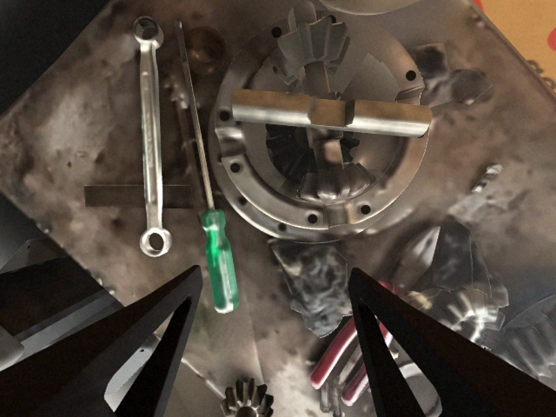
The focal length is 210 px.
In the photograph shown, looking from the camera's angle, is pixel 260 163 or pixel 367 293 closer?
pixel 367 293

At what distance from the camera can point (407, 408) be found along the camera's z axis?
0.08 meters

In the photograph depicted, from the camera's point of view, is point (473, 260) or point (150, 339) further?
point (150, 339)

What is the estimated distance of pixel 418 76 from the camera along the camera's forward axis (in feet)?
0.54

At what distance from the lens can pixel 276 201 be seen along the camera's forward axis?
17.1 cm

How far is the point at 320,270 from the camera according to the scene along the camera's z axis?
22.3 cm

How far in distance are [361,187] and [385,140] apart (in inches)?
2.91

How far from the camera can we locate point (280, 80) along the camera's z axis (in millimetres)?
195

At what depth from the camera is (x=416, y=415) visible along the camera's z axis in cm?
7.5

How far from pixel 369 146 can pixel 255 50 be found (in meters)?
0.13

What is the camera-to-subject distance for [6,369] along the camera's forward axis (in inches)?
1.84

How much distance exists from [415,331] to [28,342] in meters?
0.55

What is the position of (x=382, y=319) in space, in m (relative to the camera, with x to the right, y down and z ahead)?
(0.038, 0.040, 0.078)

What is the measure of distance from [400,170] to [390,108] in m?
0.05

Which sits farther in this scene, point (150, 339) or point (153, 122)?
point (150, 339)

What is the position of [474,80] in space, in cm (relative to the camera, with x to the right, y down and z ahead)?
(20.1, -13.1, 21.9)

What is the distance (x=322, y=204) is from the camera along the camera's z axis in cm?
17.1
